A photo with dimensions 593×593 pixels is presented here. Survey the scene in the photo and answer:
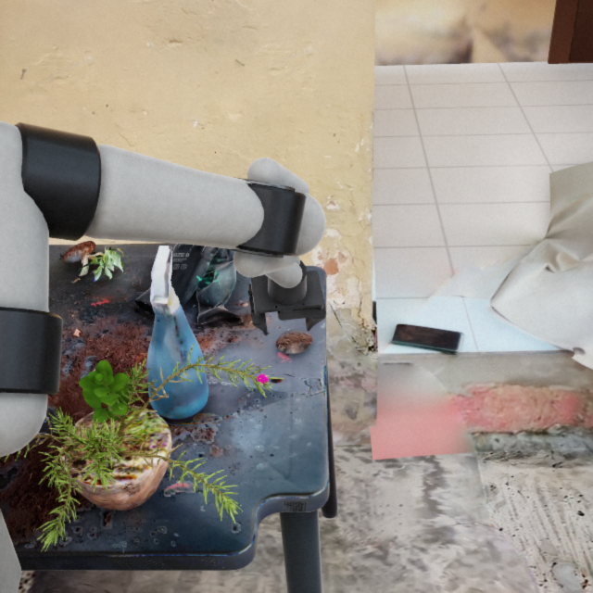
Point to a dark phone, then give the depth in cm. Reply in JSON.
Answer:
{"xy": [435, 337], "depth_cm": 200.3}

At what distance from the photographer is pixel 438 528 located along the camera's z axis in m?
1.893

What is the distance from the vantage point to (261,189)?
78.2 cm

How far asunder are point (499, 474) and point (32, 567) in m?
1.276

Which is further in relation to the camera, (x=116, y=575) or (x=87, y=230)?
(x=116, y=575)

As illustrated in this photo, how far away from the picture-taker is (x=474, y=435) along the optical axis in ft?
6.816

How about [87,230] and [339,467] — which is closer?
[87,230]

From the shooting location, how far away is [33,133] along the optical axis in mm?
645

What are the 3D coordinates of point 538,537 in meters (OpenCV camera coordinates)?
(0.539, 0.537, 1.856)

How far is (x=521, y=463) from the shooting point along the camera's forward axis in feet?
6.666

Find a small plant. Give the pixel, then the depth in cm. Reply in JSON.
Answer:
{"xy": [114, 258], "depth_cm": 146.6}

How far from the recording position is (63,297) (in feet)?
4.816

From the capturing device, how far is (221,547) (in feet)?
3.337

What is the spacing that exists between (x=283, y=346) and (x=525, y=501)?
92.2 centimetres

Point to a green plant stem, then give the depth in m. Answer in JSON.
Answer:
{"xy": [50, 536], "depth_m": 0.877}

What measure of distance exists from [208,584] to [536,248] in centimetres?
121.1

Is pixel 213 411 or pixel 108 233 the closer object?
pixel 108 233

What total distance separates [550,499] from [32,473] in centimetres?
127.7

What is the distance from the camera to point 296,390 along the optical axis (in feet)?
4.091

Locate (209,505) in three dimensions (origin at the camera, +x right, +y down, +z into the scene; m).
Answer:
(-0.111, 0.269, 1.071)
